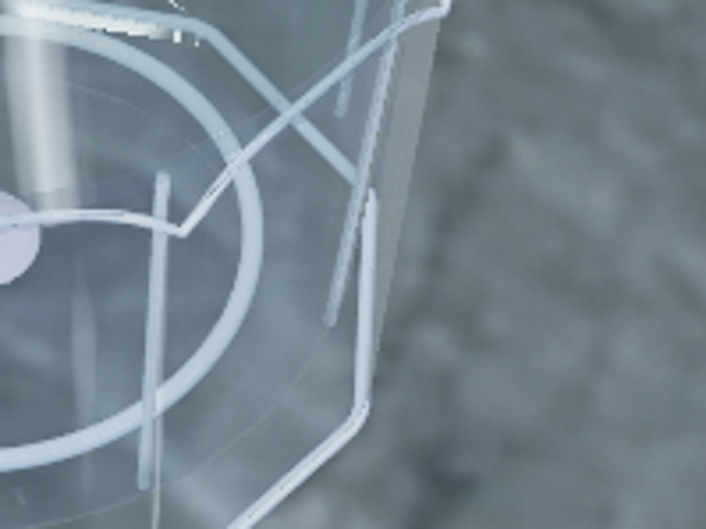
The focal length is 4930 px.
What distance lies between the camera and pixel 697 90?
1.296 ft

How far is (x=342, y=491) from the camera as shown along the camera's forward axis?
1.216ft

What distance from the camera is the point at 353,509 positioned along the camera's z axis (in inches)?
14.55

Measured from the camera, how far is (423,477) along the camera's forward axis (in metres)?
0.372
